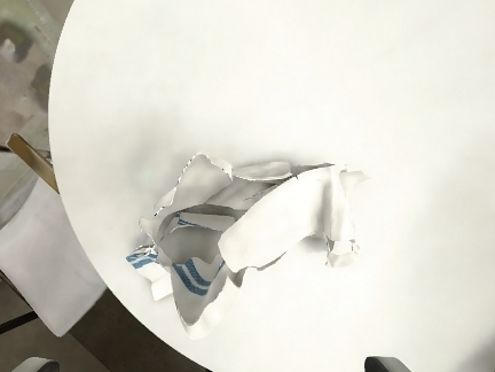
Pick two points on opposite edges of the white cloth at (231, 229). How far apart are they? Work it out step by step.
True size ≈ 30.6 cm
Edges: (140, 274), (352, 171)
Apparent size = sqrt((352 - 140)^2 + (274 - 171)^2) = 236 px
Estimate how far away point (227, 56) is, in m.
0.34
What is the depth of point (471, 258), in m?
0.30
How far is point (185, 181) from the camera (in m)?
0.24
